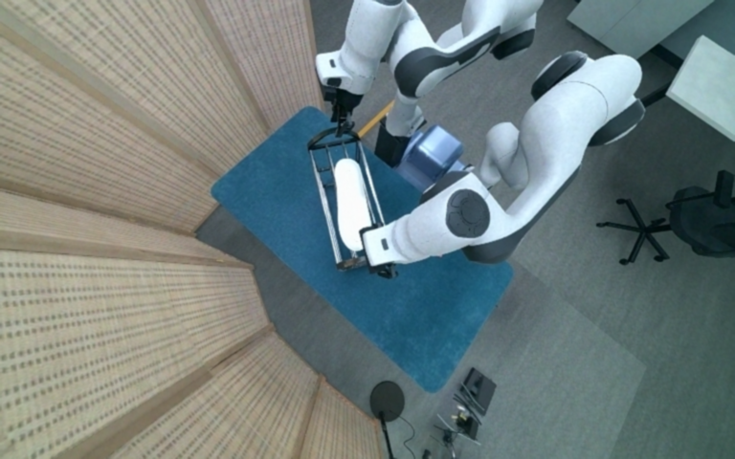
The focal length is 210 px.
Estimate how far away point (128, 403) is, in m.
0.56
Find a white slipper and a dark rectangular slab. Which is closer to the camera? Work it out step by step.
White slipper: at (356, 217), depth: about 64.7 cm
Dark rectangular slab: at (475, 382), depth: about 157.7 cm
Depths: 64.7 < 157.7
Closer: white slipper
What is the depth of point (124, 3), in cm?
74.4
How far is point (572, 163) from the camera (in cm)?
35.8
